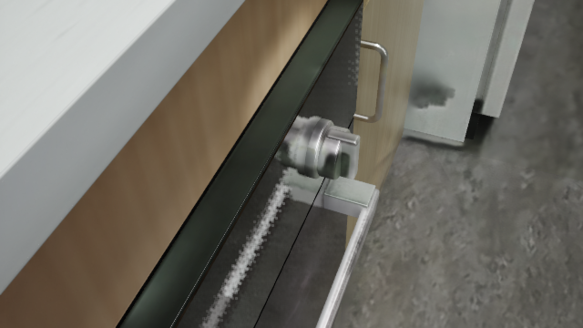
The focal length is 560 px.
- Need depth of the oven knob at pixel (324, 142) from the camera. Reply in plain English.
- Relative to the camera, the oven knob at pixel (324, 142) sits at a depth of 0.40 m.
- Report the depth value at pixel (50, 85). Reply in plain English.
- Pixel (50, 85) lies at roughly 0.16 m from the camera.
- Estimate the distance that separates pixel (553, 213) and the oven knob at pixel (324, 142). Reply in plain English.
- Going straight from pixel (553, 213) to the oven knob at pixel (324, 142) covers 0.97 m.
- Are the camera and pixel (490, 211) less than 2 m apart? Reply YES or NO.
- YES
- Estimate how far from the lens pixel (551, 203) is. Reply in plain English.
- The scene depth at pixel (551, 203) is 1.22 m.
- Need depth of pixel (490, 185) from the camera. Reply in plain English.
- In camera coordinates, pixel (490, 185) has a depth of 1.26 m.
- What depth would a depth sensor at the camera report for pixel (526, 181)? Reply in plain English.
- The depth of pixel (526, 181) is 1.26 m.
- What's the camera depth reading for pixel (511, 233)? Reply in plain English.
- The estimated depth of pixel (511, 233) from the camera is 1.17 m.
